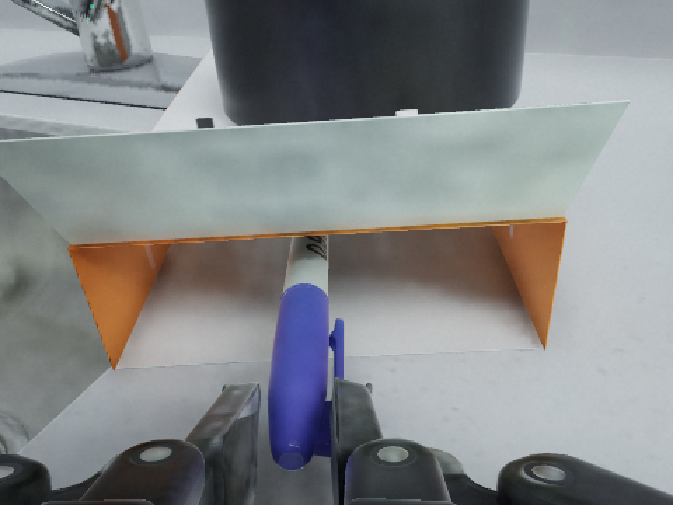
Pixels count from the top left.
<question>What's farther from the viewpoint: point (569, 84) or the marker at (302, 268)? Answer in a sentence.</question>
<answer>That would be point (569, 84).</answer>
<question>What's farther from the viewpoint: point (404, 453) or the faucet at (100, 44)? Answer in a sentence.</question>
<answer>That would be the faucet at (100, 44).</answer>
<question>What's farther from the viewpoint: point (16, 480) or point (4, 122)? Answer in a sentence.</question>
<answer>That would be point (4, 122).</answer>
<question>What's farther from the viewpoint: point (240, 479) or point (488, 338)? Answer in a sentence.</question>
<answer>That would be point (488, 338).</answer>
